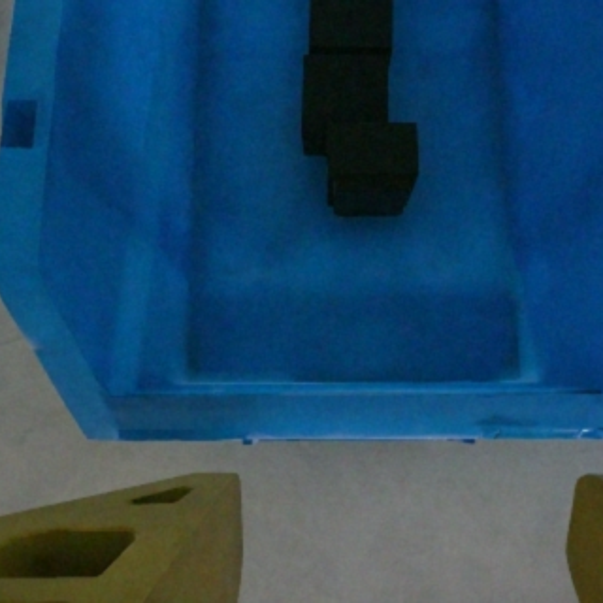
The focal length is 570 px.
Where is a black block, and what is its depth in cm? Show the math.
Position in the image: (387, 149)
Edges: (372, 122), (372, 216)
Size in the image = 216 - 122 = 94 px
Physical size: about 3.5 cm
Distance = focal length * physical size / size in the image = 570 * 3.5 / 94 = 21.2 cm
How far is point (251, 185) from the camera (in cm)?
22.8
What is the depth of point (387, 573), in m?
0.20
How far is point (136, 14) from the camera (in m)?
0.17
